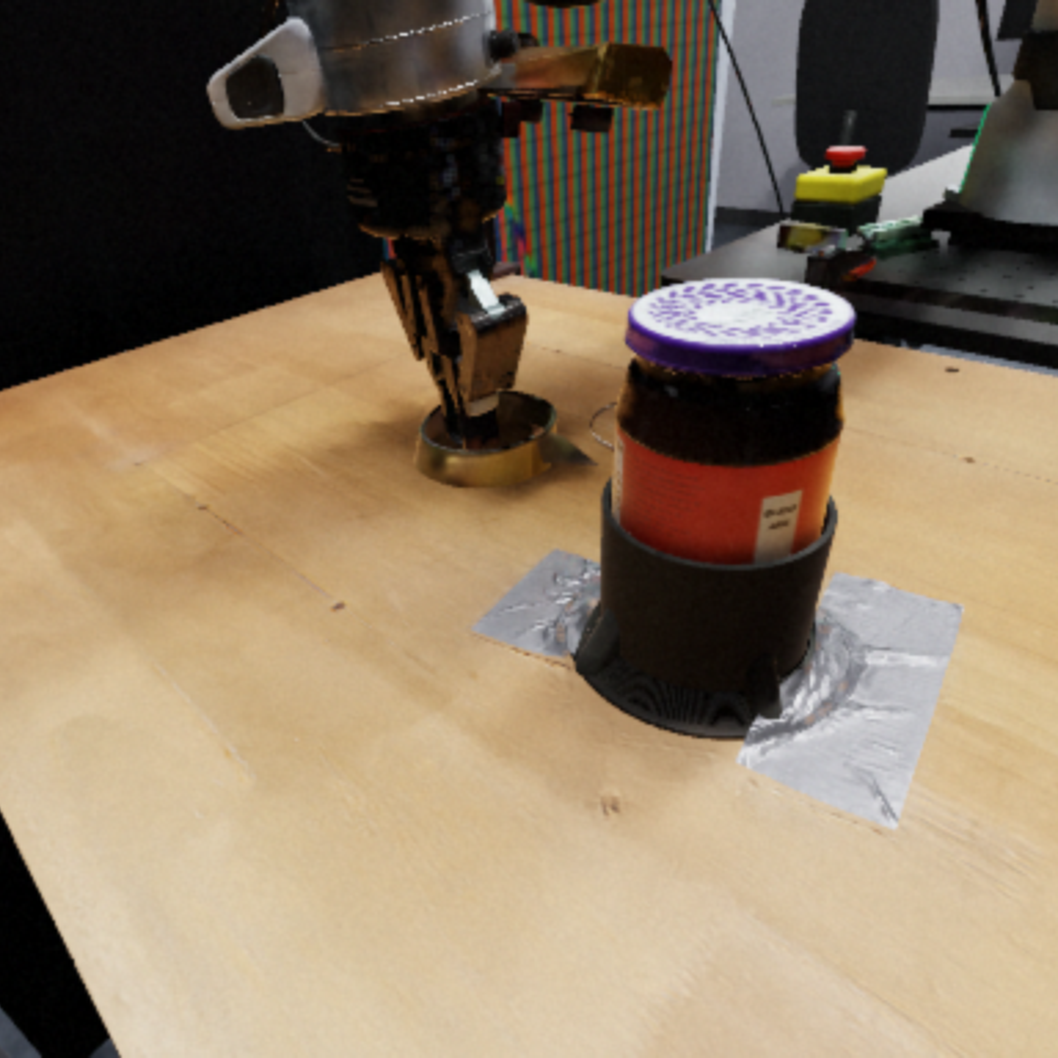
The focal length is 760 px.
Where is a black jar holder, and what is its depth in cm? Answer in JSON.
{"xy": [676, 610], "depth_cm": 25.7}
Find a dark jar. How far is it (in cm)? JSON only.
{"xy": [737, 458], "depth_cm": 22.4}
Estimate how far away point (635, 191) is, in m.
1.483
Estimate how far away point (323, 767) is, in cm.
27.1
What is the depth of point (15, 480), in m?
0.487
